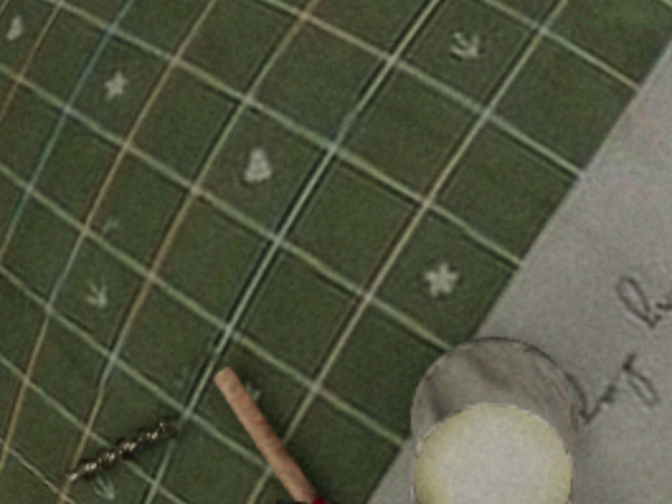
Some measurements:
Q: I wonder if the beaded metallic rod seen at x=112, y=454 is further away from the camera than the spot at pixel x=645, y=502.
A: Yes.
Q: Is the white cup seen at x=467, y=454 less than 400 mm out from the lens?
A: Yes.
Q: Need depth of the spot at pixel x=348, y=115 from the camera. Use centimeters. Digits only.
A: 27.7
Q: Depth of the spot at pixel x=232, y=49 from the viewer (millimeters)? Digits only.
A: 293
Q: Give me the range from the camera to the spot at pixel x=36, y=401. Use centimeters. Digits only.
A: 31.9
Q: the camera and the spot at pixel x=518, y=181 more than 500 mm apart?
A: No.
